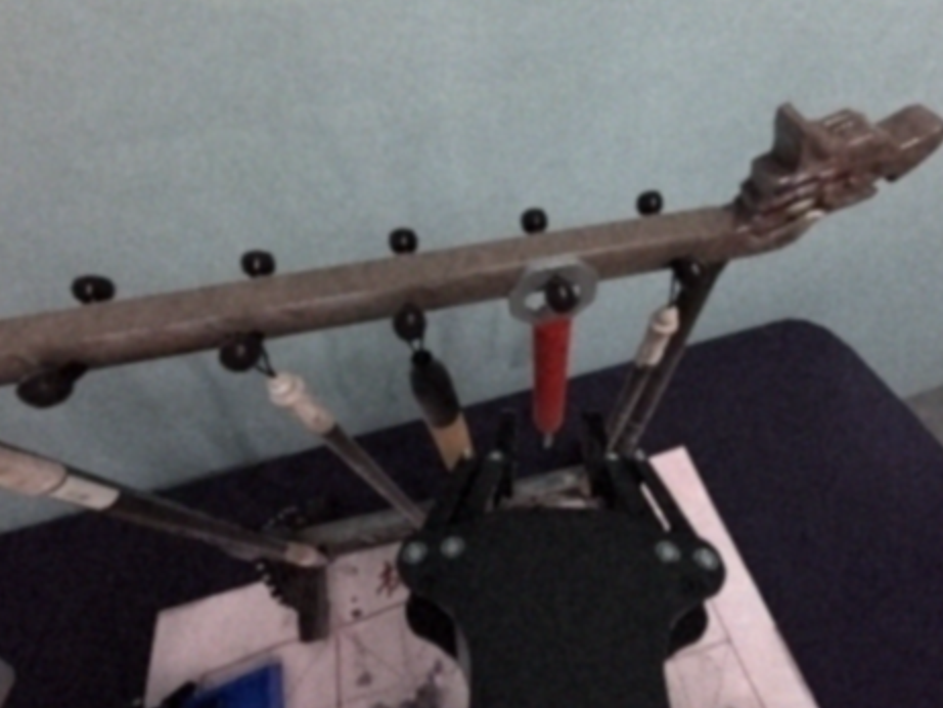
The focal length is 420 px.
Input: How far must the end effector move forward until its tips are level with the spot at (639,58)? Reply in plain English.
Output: The along-axis distance from the fingertips to the spot at (639,58) works out to 12.1 centimetres.
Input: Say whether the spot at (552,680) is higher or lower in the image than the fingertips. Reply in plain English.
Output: In the image, the spot at (552,680) appears lower than the fingertips.
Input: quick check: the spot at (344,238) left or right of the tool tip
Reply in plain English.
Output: Horizontally, the spot at (344,238) is offset from the gripper to the left.
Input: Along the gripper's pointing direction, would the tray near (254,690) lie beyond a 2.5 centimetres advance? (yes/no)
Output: no
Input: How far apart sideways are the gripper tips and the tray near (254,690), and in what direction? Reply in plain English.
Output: The side-to-side move that centers the gripper on the tray near (254,690) is 21.7 centimetres to the left.
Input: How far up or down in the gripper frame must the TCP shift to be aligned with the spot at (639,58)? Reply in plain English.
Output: The up/down move of the end effector in its own frame that lines it up with the spot at (639,58) is 14.6 centimetres up.
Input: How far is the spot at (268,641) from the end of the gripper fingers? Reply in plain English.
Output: The gap between the jaw tips and the spot at (268,641) is about 34.6 centimetres.
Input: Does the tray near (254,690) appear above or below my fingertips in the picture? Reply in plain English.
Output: The tray near (254,690) appears below the fingertips in the picture.
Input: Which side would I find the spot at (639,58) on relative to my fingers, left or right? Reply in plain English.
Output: With respect to the fingers, the spot at (639,58) is located on the right.
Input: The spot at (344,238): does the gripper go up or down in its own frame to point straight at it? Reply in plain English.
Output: To aim directly at the spot at (344,238), the end effector must shift, in its own frame, up.
